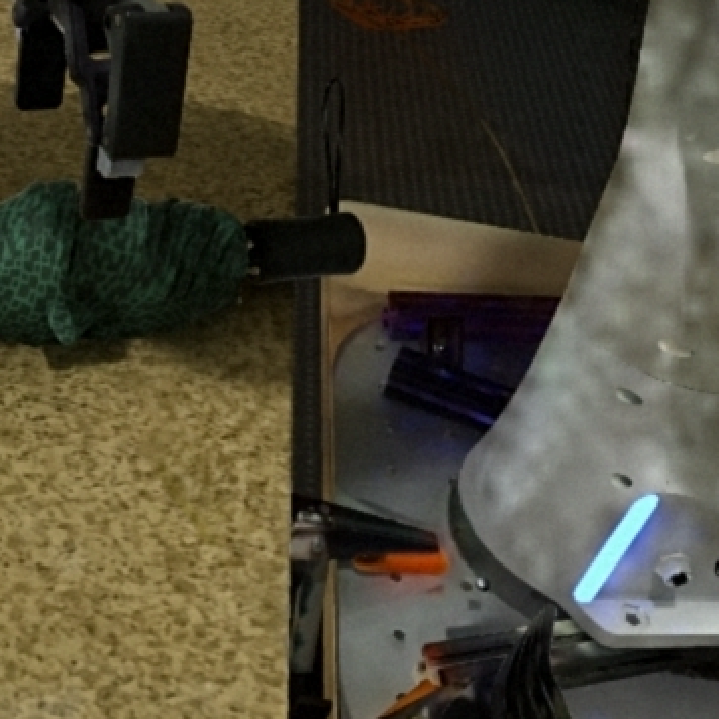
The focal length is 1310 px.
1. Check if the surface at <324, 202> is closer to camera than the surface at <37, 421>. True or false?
False.
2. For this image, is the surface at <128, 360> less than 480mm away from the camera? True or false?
False.
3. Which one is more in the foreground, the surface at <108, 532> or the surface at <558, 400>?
The surface at <108, 532>.
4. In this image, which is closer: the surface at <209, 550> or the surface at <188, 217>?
The surface at <209, 550>.
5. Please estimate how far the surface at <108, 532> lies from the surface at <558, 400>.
249mm.
